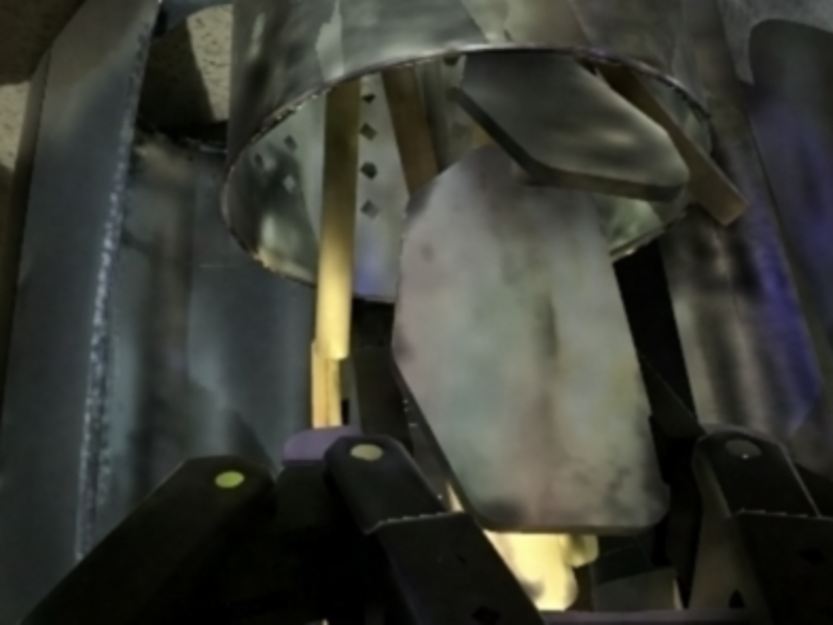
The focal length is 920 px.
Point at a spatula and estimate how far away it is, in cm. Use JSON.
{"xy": [581, 456], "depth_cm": 13.7}
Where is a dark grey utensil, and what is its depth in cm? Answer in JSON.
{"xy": [526, 119], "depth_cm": 15.6}
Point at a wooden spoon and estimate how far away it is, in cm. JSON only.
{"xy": [342, 132], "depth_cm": 26.1}
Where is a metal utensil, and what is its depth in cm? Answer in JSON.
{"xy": [441, 132], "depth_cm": 26.8}
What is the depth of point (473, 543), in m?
0.097
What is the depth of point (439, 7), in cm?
18.3
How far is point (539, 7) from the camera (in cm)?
18.1
